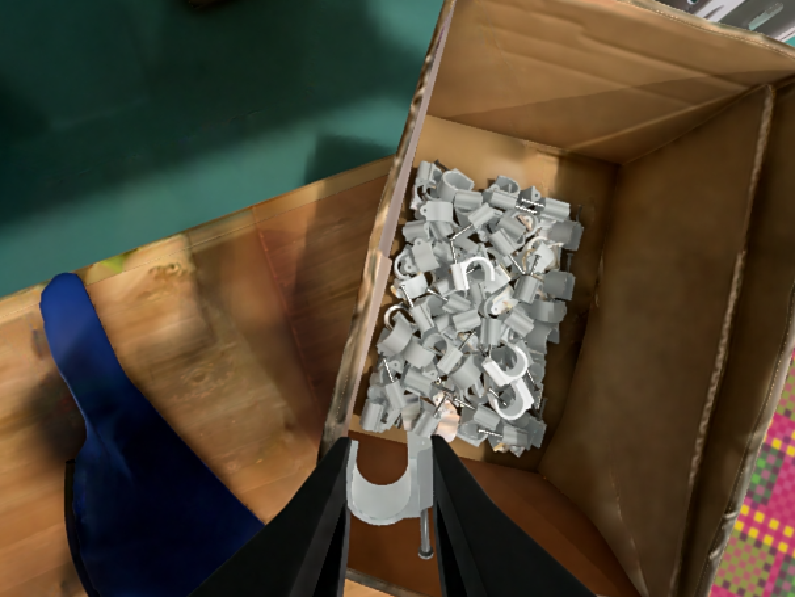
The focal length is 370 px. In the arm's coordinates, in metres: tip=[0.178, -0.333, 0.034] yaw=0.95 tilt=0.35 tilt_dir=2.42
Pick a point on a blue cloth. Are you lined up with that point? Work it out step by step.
Blue cloth: pixel (130, 538)
Going straight down, the gripper lands at: (384, 360)
Error right in the image ≈ -0.156 m
Error up in the image ≈ -0.107 m
Image right, in the arm's axes = (cos(yaw), sin(yaw)) = (cos(0.95), sin(0.95)) = (0.582, 0.813)
Image up, in the arm's axes = (-sin(yaw), cos(yaw)) = (-0.813, 0.582)
Move = error right × image right + error up × image up = -0.156 × (0.582, 0.813) + (-0.107) × (-0.813, 0.582) = (-0.004, -0.189) m
Goal = tip + move = (0.178, -0.333) + (-0.004, -0.189) = (0.174, -0.522) m
Length of the move = √((-0.004)² + (-0.189)²) = 0.189 m
Lined up (within 0.02 m)? 0.189 ≥ 0.02, so no
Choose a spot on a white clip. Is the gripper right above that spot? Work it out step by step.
White clip: pixel (497, 374)
Going straight down, the gripper lands at: (384, 360)
Error right in the image ≈ 0.064 m
Error up in the image ≈ -0.007 m
Image right, in the arm's axes = (cos(yaw), sin(yaw)) = (cos(0.95), sin(0.95)) = (0.582, 0.813)
Image up, in the arm's axes = (-sin(yaw), cos(yaw)) = (-0.813, 0.582)
Move = error right × image right + error up × image up = 0.064 × (0.582, 0.813) + (-0.007) × (-0.813, 0.582) = (0.043, 0.048) m
Goal = tip + move = (0.178, -0.333) + (0.043, 0.048) = (0.221, -0.285) m
Length of the move = √(0.043² + 0.048²) = 0.064 m
Lined up (within 0.02 m)? 0.064 ≥ 0.02, so no
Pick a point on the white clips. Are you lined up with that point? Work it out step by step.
White clips: pixel (534, 289)
Going straight down, the gripper lands at: (384, 360)
Error right in the image ≈ 0.093 m
Error up in the image ≈ 0.041 m
Image right, in the arm's axes = (cos(yaw), sin(yaw)) = (cos(0.95), sin(0.95)) = (0.582, 0.813)
Image up, in the arm's axes = (-sin(yaw), cos(yaw)) = (-0.813, 0.582)
Move = error right × image right + error up × image up = 0.093 × (0.582, 0.813) + 0.041 × (-0.813, 0.582) = (0.021, 0.099) m
Goal = tip + move = (0.178, -0.333) + (0.021, 0.099) = (0.199, -0.234) m
Length of the move = √(0.021² + 0.099²) = 0.101 m
Lined up (within 0.02 m)? 0.101 ≥ 0.02, so no
